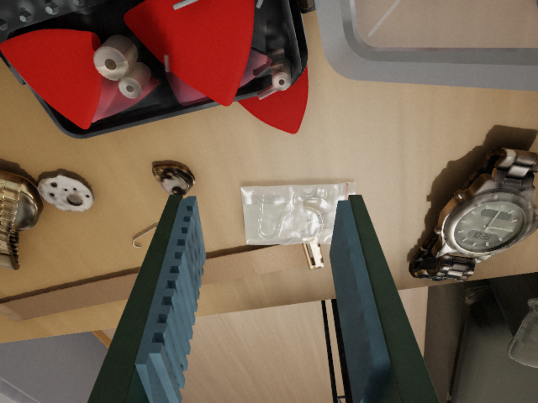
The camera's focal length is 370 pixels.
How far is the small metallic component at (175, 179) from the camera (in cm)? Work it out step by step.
Actual span ≈ 2.0 cm
Edge pixels: (156, 179), (194, 179)
Span in the image = 194 - 156 = 38 px
Depth = focal length * actual span / span in the image = 370 * 2.0 / 38 = 19.5 cm
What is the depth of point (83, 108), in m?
0.125
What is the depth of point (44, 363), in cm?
150.7
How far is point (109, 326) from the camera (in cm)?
28.6
